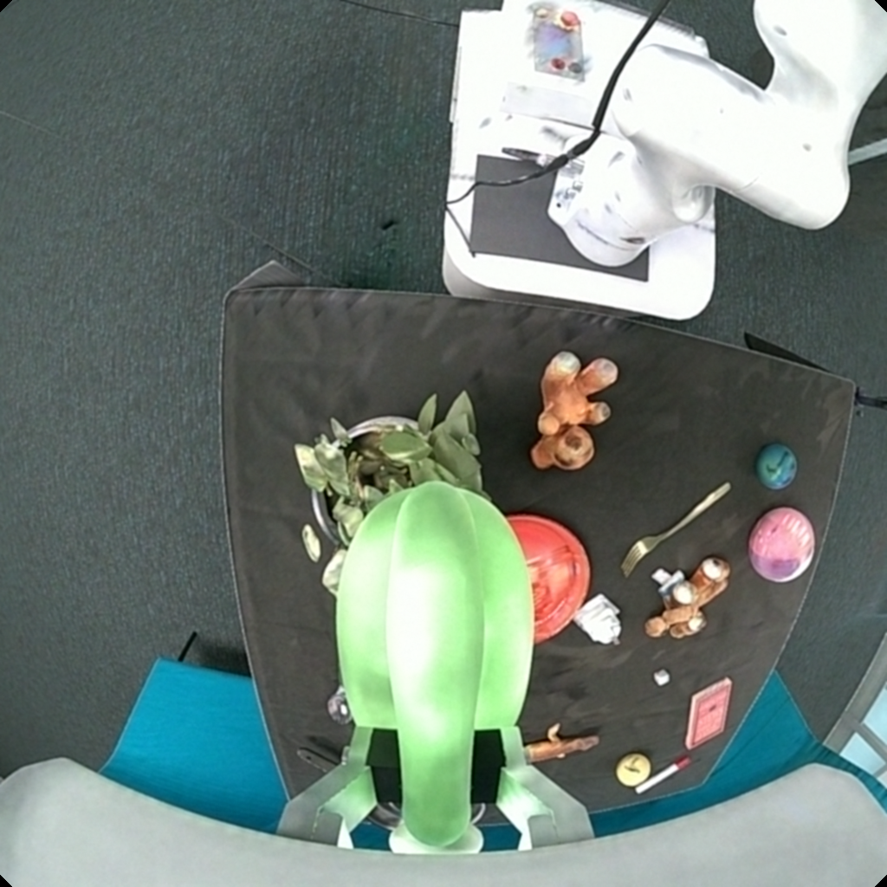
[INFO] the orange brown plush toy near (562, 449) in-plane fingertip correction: 5.1 inches right, then 1.3 inches up
